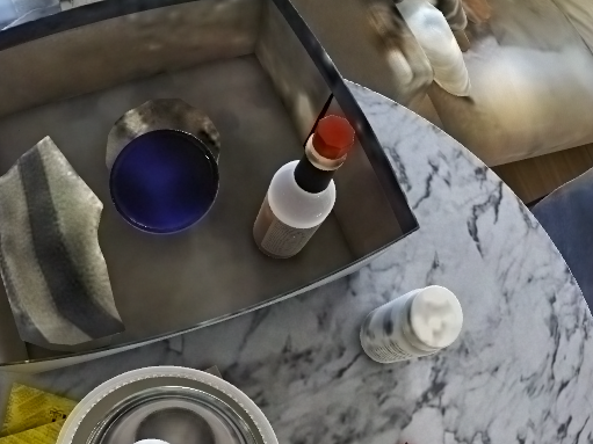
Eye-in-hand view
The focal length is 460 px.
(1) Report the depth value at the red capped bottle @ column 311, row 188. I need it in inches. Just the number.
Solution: 11.7
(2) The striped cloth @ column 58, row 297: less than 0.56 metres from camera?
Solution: Yes
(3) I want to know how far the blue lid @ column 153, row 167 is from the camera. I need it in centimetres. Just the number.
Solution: 34.1
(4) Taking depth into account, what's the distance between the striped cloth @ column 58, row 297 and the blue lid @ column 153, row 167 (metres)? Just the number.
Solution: 0.129
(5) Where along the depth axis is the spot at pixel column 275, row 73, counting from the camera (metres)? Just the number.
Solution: 0.456
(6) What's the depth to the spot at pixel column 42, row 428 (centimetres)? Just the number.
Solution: 30.2
